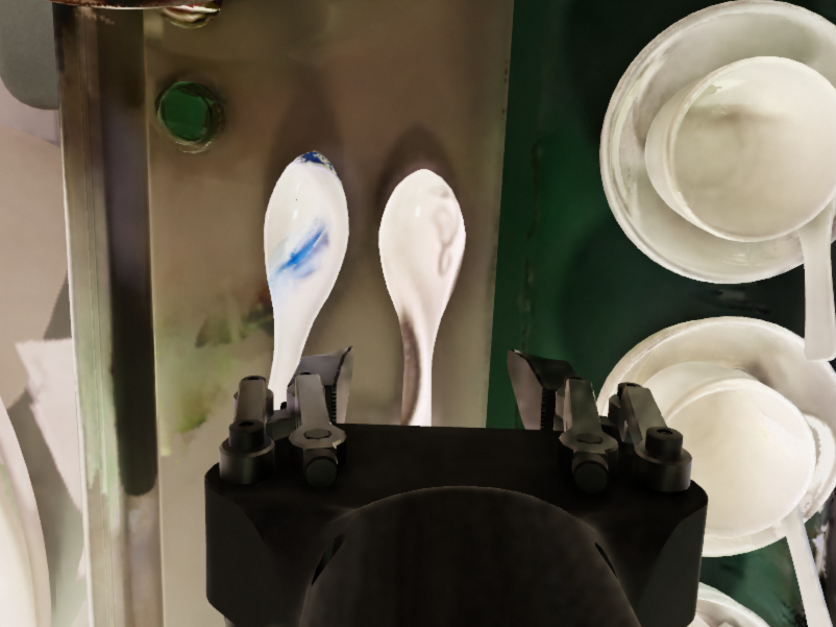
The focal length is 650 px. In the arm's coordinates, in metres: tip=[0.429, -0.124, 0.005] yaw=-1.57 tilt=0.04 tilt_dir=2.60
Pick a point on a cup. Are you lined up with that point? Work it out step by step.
Cup: at (756, 168)
Where the gripper would land: (428, 319)
Error right in the picture ~ 0.148 m
Error up in the picture ~ 0.067 m
Picture right, in the arm's axes = (cos(yaw), sin(yaw)) = (cos(-1.57), sin(-1.57)) = (0.001, -1.000)
Picture up, in the arm's axes = (-sin(yaw), cos(yaw)) = (1.000, 0.001)
Move = error right * picture right + error up * picture up = 0.148 * (0.001, -1.000) + 0.067 * (1.000, 0.001) = (0.067, -0.148) m
Goal = tip + move = (0.429, -0.124) + (0.067, -0.148) = (0.496, -0.272) m
Distance to move = sqrt(0.067**2 + (-0.148)**2) = 0.162 m
Lined up (within 0.02 m)? 0.162 >= 0.02, so no
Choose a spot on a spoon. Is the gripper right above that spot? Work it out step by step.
Spoon: at (826, 343)
Where the gripper would land: (428, 319)
Error right in the picture ~ 0.152 m
Error up in the picture ~ 0.003 m
Picture right, in the arm's axes = (cos(yaw), sin(yaw)) = (cos(-1.57), sin(-1.57)) = (0.001, -1.000)
Picture up, in the arm's axes = (-sin(yaw), cos(yaw)) = (1.000, 0.001)
Move = error right * picture right + error up * picture up = 0.152 * (0.001, -1.000) + 0.003 * (1.000, 0.001) = (0.003, -0.152) m
Goal = tip + move = (0.429, -0.124) + (0.003, -0.152) = (0.432, -0.276) m
Distance to move = sqrt(0.003**2 + (-0.152)**2) = 0.152 m
Lined up (within 0.02 m)? 0.152 >= 0.02, so no
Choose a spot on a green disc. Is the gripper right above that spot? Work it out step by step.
Green disc: at (202, 122)
Where the gripper would land: (428, 319)
Error right in the picture ~ -0.095 m
Error up in the picture ~ 0.083 m
Picture right, in the arm's axes = (cos(yaw), sin(yaw)) = (cos(-1.57), sin(-1.57)) = (0.001, -1.000)
Picture up, in the arm's axes = (-sin(yaw), cos(yaw)) = (1.000, 0.001)
Move = error right * picture right + error up * picture up = -0.095 * (0.001, -1.000) + 0.083 * (1.000, 0.001) = (0.083, 0.095) m
Goal = tip + move = (0.429, -0.124) + (0.083, 0.095) = (0.512, -0.029) m
Distance to move = sqrt(0.083**2 + 0.095**2) = 0.126 m
Lined up (within 0.02 m)? 0.126 >= 0.02, so no
